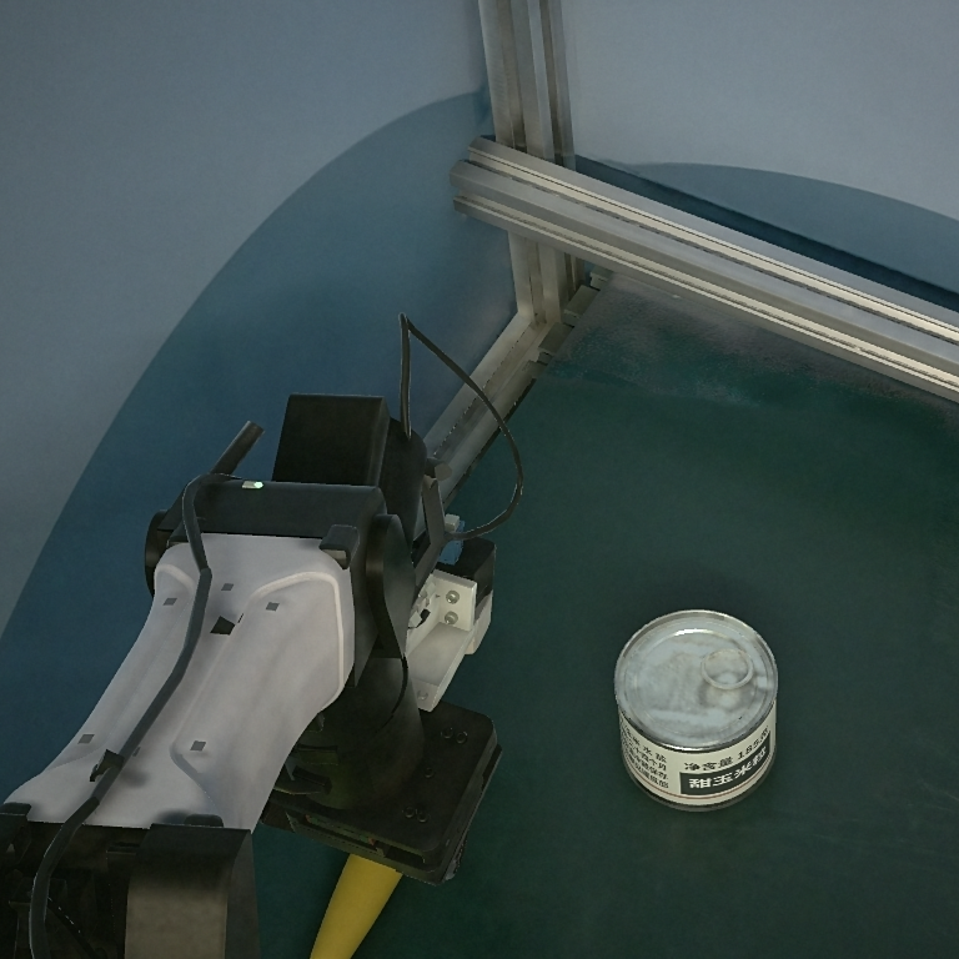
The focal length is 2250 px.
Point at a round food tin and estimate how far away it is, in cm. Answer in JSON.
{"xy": [676, 738], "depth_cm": 100.0}
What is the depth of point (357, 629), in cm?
78.6
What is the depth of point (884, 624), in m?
1.094
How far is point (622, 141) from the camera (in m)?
1.173
